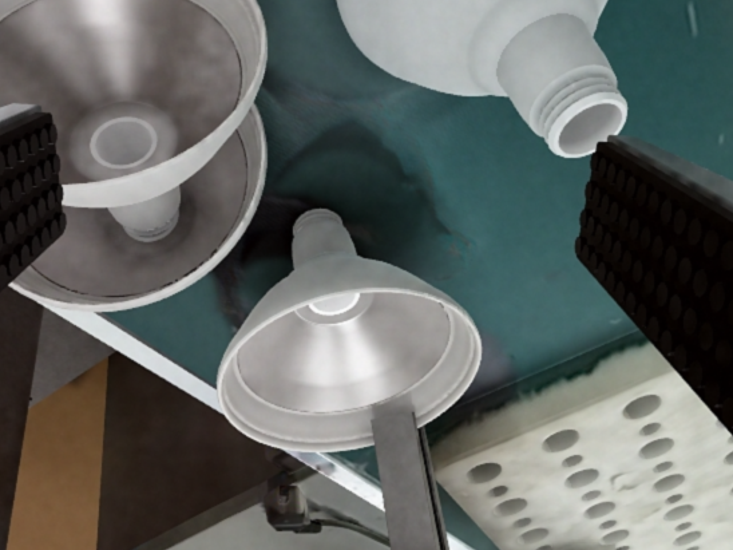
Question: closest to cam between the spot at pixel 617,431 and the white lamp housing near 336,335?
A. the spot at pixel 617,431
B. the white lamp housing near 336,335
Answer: B

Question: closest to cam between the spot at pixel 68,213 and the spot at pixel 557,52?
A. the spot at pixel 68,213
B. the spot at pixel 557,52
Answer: B

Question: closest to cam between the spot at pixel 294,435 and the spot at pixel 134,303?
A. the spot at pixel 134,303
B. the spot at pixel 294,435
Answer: A

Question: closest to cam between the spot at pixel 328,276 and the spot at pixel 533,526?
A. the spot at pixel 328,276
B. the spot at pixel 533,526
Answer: A

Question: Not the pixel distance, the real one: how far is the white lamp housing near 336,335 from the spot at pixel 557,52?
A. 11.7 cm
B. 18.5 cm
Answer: B

